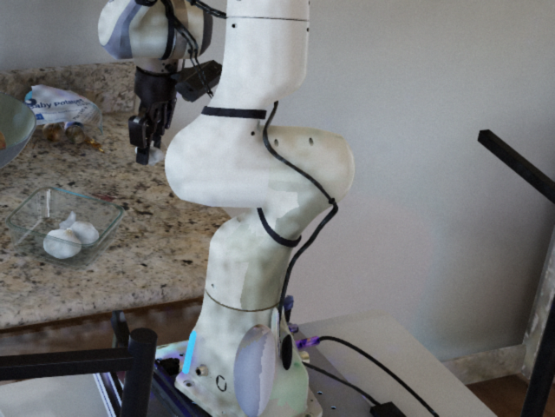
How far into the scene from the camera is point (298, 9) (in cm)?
185.7

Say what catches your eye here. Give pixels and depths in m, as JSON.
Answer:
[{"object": "clear container", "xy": [94, 211], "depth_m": 2.437}]

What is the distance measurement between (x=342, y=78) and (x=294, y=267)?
0.48 meters

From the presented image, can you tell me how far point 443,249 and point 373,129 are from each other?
46.4cm

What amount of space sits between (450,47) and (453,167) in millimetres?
331

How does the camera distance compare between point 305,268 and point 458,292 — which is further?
point 458,292

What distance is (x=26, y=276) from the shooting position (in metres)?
2.31

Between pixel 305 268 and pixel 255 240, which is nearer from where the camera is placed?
pixel 255 240

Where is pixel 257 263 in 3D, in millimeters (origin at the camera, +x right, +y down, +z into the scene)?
(-26, 74, 1923)

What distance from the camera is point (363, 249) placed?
3.45 m

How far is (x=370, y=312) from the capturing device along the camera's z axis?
235.4 centimetres

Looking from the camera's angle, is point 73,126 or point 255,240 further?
point 73,126

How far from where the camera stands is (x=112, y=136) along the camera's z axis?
2.79 m

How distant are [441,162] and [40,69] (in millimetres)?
1093

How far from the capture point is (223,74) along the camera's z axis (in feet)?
6.18

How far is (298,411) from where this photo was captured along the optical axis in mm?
1985

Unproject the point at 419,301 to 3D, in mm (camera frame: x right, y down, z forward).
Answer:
(360, 234, 3637)

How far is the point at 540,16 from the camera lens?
11.019 ft
